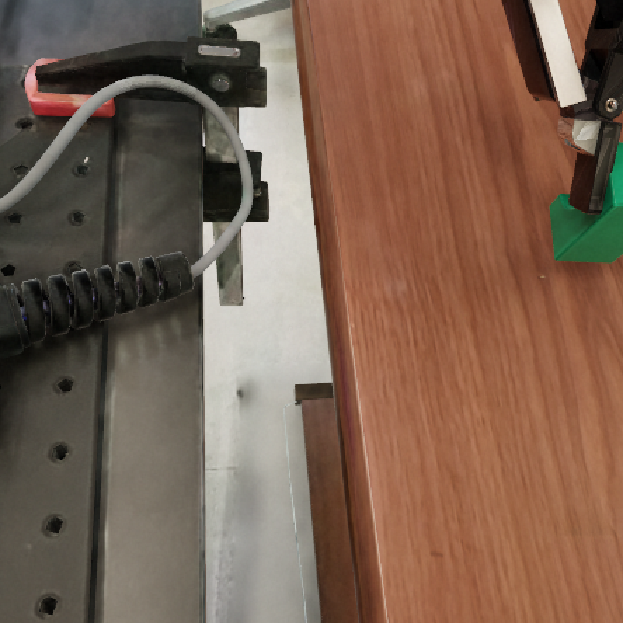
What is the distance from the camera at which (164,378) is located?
280 millimetres

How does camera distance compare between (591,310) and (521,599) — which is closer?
(521,599)

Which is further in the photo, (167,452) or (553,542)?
(553,542)

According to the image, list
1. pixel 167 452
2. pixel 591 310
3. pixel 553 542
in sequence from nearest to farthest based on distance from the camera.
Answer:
pixel 167 452 → pixel 553 542 → pixel 591 310

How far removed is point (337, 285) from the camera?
33.7 centimetres

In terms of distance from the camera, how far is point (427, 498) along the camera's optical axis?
0.292m

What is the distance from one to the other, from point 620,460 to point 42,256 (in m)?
0.267

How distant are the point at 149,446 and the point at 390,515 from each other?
10.3cm

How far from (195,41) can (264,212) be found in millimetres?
115

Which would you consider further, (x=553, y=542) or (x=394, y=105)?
(x=394, y=105)

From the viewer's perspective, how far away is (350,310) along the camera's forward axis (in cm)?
32.9

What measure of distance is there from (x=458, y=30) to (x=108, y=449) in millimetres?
328

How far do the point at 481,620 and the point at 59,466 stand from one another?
172 mm

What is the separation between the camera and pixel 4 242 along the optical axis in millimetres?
287

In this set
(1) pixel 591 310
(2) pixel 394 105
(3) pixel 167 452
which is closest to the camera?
(3) pixel 167 452

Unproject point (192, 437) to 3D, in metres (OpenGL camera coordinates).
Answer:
(-0.046, -0.049, -0.270)

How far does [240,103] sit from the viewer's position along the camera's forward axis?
1.052 ft

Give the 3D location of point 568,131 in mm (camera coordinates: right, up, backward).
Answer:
(105, 73, -275)

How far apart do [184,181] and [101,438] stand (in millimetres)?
126

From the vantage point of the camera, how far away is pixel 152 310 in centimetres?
29.3

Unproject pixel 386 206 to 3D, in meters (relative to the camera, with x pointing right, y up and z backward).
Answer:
(0.040, 0.055, -0.359)

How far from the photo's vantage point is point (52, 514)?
24.2 centimetres

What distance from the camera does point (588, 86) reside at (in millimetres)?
266
